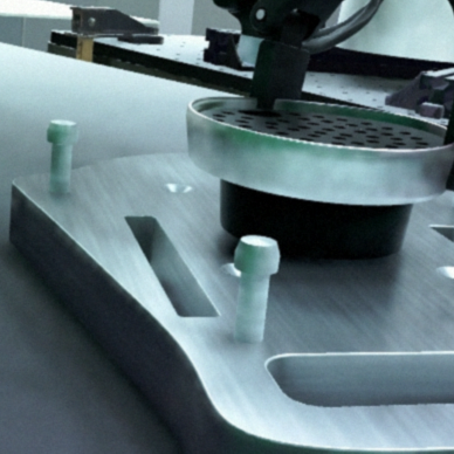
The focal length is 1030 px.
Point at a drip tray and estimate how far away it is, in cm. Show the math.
Pixel: (373, 198)
Edges: (188, 156), (412, 207)
Size in the image = √((412 - 188)² + (207 - 156)²) = 230 px
Physical size ≈ 7.3 cm
Distance from the camera = focal length · physical size / size in the image = 1030 · 7.3 / 230 = 32.7 cm
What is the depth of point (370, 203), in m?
0.30
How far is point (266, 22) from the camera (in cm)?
36.7
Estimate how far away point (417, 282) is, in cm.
30.9
